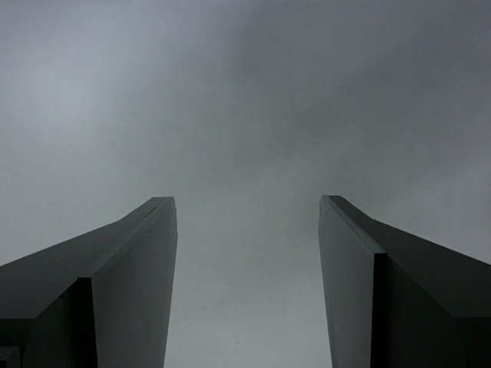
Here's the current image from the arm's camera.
Query: What lateral and vertical jog brings the TCP onto the line toward the point at (143, 12)? Tell me briefly.
Result: 35 mm left and 69 mm up should do it.
Query: distance gripper fingertips→the point at (267, 151)? Tell me briefly.
Result: 70 mm away.
Query: How far do I need to slide sideways to line up with the point at (252, 317)? Tell me briefly.
Result: I'd say 2 mm right.
Query: How much approach distance remains between the fingertips and the point at (143, 12)? Tell me briefly.
Result: 47 mm ahead.
